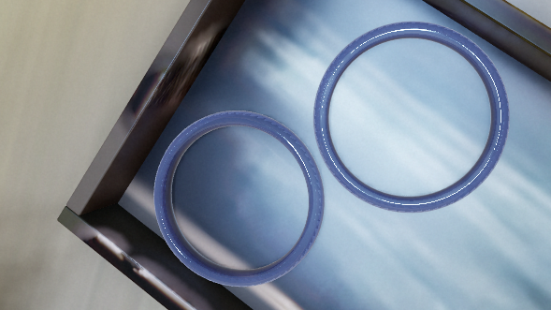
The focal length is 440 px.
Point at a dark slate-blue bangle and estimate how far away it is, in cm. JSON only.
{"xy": [500, 130], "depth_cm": 15.2}
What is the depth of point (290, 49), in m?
0.17
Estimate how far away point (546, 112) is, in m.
0.16
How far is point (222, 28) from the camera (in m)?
0.17
